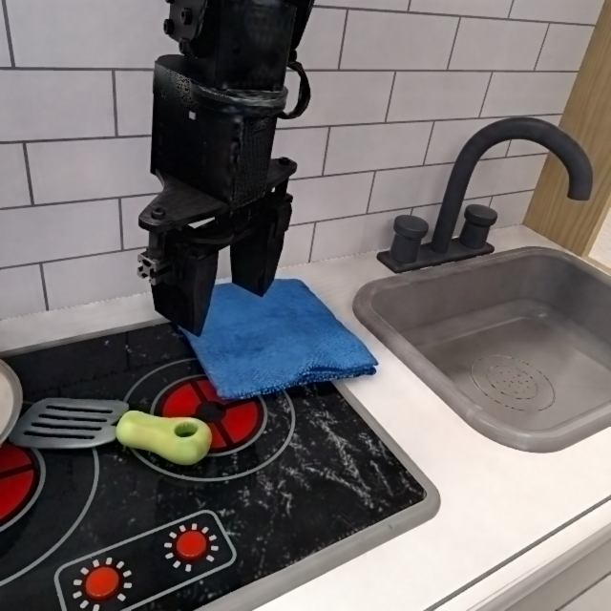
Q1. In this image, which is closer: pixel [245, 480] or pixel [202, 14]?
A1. pixel [202, 14]

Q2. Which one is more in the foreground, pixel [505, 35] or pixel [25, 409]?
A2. pixel [25, 409]

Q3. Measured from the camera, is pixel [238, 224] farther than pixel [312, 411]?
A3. no

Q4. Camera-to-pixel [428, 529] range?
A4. 269 mm

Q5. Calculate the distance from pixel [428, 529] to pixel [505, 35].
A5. 367 mm

